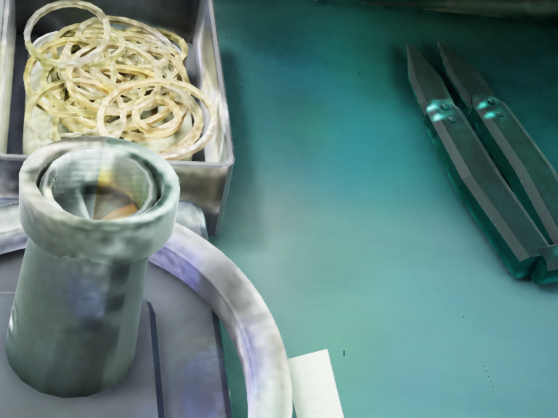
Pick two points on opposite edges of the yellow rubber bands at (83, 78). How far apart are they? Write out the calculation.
Physical size ~ 4.4 cm
Endpoints: (23, 76), (190, 83)
Apparent size = sqrt((190 - 23)**2 + (83 - 76)**2) = 167 px
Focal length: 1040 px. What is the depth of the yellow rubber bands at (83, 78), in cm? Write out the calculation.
Depth = focal length * physical size / apparent size = 1040 * 4.4 / 167 = 27.4 cm
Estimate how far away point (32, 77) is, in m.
0.29
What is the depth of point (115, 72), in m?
0.28
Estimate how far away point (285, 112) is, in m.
0.31
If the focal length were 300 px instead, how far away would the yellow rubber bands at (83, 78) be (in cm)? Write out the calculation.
Depth = focal length * physical size / apparent size = 300 * 4.4 / 167 = 7.9 cm
